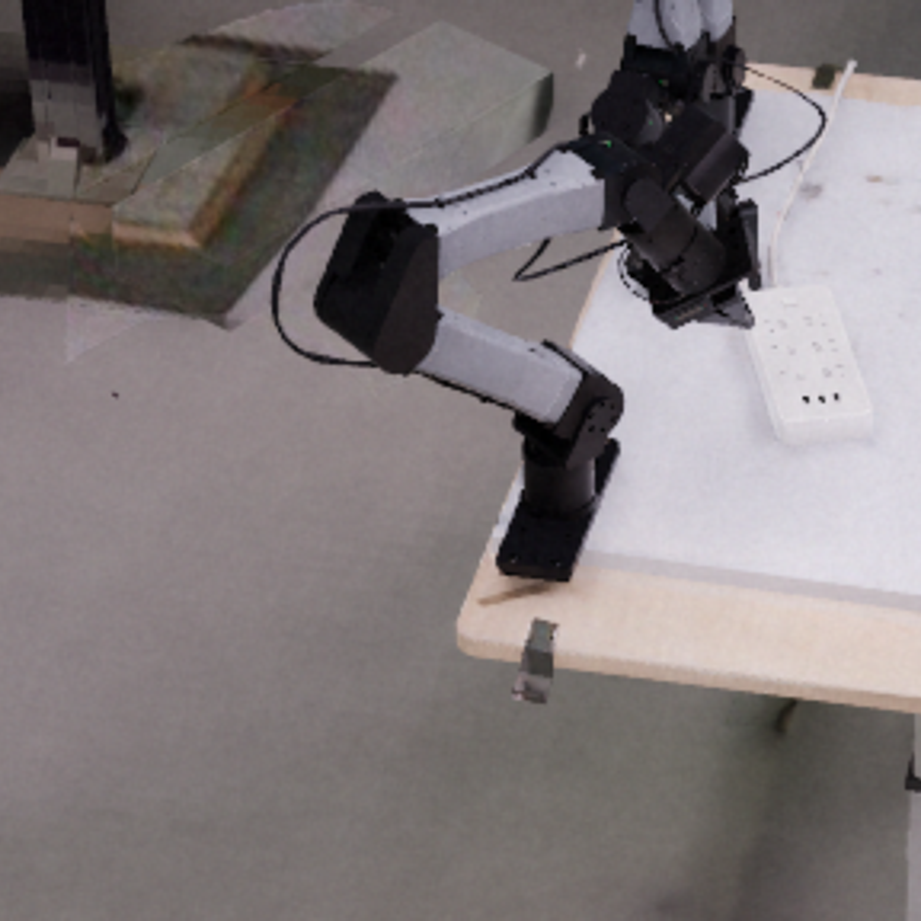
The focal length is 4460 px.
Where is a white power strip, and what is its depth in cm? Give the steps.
Pixel: (823, 401)
Edges: (759, 380), (850, 350)
Size in the image = √((850 − 759)² + (380 − 350)²) = 96 px
Real size ≈ 9.2 cm
Depth = focal length × real size ÷ size in the image = 4460 × 9.2 ÷ 96 = 427.4 cm
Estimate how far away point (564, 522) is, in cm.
393.8
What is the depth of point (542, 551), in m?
3.905
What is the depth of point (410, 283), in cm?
365.8
